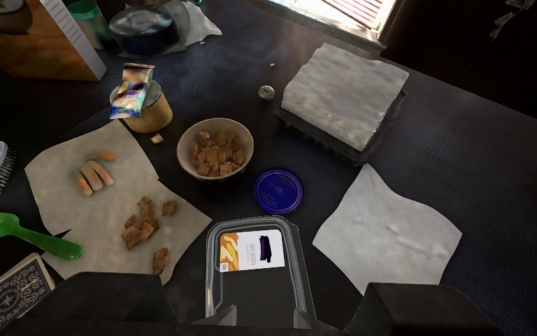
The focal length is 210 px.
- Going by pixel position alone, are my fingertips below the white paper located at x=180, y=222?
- Yep.
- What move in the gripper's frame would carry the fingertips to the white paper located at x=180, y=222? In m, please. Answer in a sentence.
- Go 0.135 meters to the left, 0.042 meters down and 0.175 meters forward.
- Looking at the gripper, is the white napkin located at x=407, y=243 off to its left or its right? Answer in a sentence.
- To grasp the white napkin located at x=407, y=243, the jaws have to slide right.
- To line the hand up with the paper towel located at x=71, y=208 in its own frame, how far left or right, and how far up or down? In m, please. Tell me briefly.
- It's 0.303 meters to the left and 0.024 meters down.
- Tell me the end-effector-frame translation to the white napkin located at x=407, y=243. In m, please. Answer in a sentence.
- Shift 0.205 meters to the right, 0.070 meters down and 0.170 meters forward.
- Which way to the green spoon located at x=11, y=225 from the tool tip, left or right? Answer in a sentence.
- Relative to the end effector, the green spoon located at x=11, y=225 falls on the left.
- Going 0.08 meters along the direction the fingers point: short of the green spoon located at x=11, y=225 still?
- Yep
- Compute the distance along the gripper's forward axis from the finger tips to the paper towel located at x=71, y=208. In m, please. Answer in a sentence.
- Projected onto the approach axis, the distance from the fingertips to the paper towel located at x=71, y=208 comes to 0.182 meters.
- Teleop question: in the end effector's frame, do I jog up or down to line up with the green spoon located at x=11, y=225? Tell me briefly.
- Move the gripper down.
